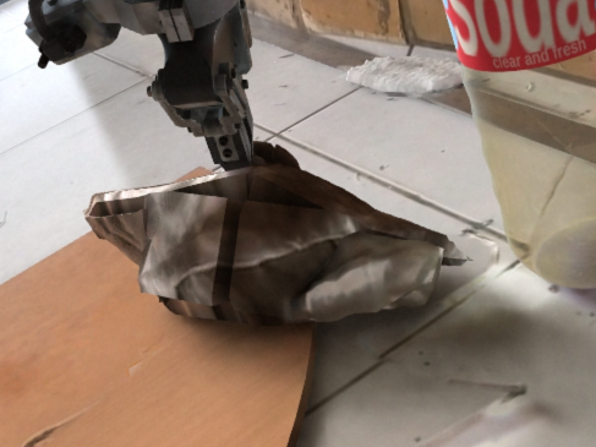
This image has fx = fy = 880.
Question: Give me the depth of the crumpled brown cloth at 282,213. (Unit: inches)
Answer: 18.5

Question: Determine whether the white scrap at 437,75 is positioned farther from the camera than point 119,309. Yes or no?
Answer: yes

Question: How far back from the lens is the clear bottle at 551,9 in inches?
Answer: 14.2

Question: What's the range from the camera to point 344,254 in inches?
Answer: 18.5

